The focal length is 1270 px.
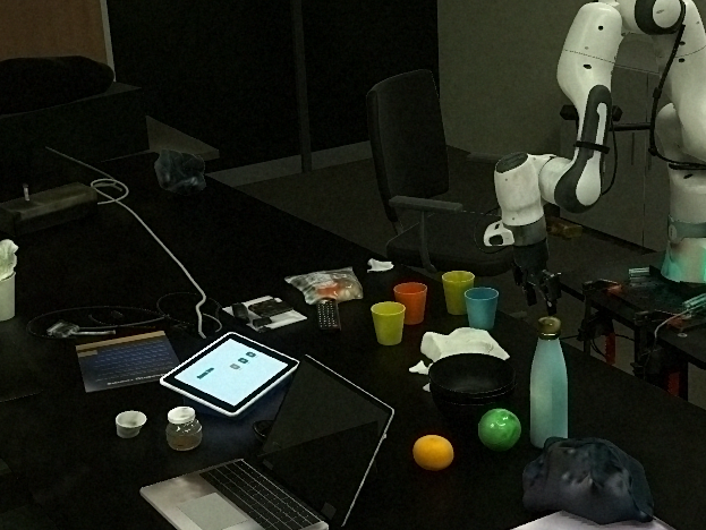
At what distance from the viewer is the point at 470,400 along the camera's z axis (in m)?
2.47

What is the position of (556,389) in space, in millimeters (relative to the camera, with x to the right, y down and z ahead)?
(381, 232, 2380)

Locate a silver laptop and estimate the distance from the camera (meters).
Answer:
(314,419), 2.365 meters

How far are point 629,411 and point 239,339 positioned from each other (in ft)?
2.83

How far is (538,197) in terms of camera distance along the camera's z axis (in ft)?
8.63

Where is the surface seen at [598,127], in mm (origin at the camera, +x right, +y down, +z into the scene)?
(496, -278, 2565)

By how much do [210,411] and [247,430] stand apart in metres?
0.12

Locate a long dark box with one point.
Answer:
(9, 214)

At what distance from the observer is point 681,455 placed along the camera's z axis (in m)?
2.38

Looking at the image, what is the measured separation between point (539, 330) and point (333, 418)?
0.42 metres

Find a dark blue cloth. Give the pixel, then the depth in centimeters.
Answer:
(577, 466), 217.7 centimeters

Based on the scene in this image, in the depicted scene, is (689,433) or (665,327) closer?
(689,433)

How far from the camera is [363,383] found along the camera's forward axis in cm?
274.8

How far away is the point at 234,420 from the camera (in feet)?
8.58

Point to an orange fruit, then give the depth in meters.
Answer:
[442, 456], 2.349 meters

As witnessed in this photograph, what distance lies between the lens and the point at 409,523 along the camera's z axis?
7.259 feet

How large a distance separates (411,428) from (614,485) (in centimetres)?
52.5

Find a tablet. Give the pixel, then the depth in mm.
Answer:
(238,361), 2746 mm

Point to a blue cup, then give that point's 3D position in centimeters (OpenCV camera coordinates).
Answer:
(476, 304), at (28.5, 9.0, 293.9)

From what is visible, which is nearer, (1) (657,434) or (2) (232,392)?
(1) (657,434)

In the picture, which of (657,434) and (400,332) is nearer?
(657,434)

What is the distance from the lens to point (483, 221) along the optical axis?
453.8cm

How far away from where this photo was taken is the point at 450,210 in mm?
4056
